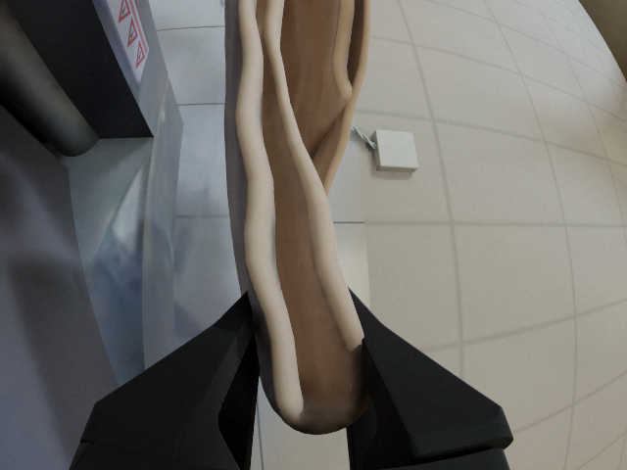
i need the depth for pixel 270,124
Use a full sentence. The camera sees pixel 270,124 at a depth of 9.1 cm.
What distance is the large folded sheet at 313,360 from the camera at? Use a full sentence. The z-distance from the camera to the large folded sheet at 313,360 is 11.8 cm.
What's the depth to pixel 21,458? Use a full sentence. Pixel 21,458 sits 10.4 cm from the camera.
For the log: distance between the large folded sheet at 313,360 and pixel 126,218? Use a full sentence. The actual distance between the large folded sheet at 313,360 and pixel 126,218 is close to 30.7 cm.
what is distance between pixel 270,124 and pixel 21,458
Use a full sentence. The segment joining pixel 270,124 and pixel 21,458 has a length of 23.4 cm.
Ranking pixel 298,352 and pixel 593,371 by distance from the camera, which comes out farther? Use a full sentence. Comparing how far pixel 298,352 and pixel 593,371 are from the camera, the farther is pixel 593,371.
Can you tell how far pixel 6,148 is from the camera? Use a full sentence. Measured from the camera, pixel 6,148 is 19.0 cm away.
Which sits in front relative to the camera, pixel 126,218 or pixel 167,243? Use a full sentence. Of pixel 126,218 and pixel 167,243, the lower depth value goes to pixel 126,218.
